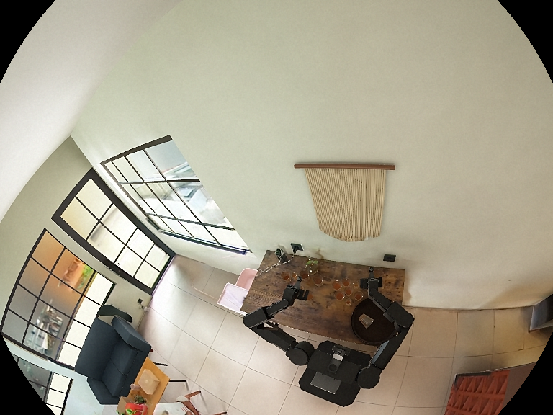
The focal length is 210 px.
### Quick one: depth of the point at (336,315)? Answer in a sentence.
The camera sees the point at (336,315) at a depth of 1.30 m.

### From this vantage point, how far off is the point at (324,284)? Tell me briefly.
The depth of the point at (324,284) is 1.49 m.

### Work out how far the point at (348,222) is from the camera's viewpoint. Answer in a sentence.
The distance between the lens and the point at (348,222) is 1.15 m.

### Tell me the distance from the camera to the point at (304,259). Answer in a sentence.
From the viewpoint of this photo, the point at (304,259) is 1.70 m away.

### quick q: the point at (332,177) under 0.4 m from the cam?
No

